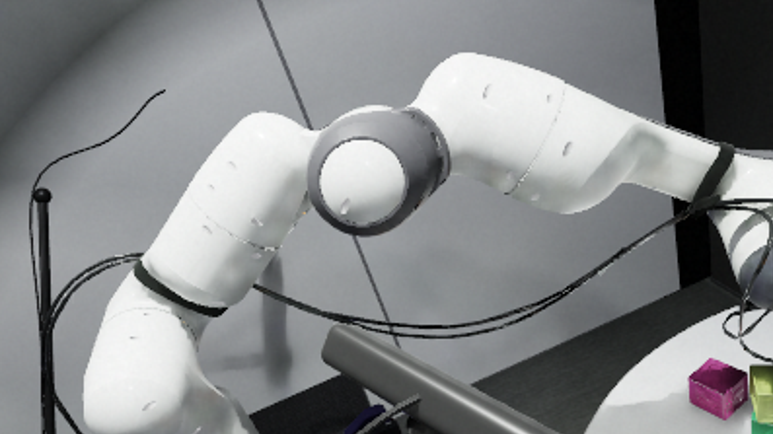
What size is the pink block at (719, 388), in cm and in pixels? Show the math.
True size ≈ 8.4 cm
Edges: (691, 374), (745, 401)
Apparent size = sqrt((745 - 691)^2 + (401 - 374)^2) = 60 px
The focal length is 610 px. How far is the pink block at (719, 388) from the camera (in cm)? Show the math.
Depth = focal length * true size / apparent size = 610 * 8.4 / 60 = 85.4 cm
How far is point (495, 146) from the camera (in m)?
0.52
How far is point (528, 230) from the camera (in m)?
1.88
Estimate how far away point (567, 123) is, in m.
0.51
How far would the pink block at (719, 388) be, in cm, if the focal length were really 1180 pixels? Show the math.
Depth = focal length * true size / apparent size = 1180 * 8.4 / 60 = 165.2 cm
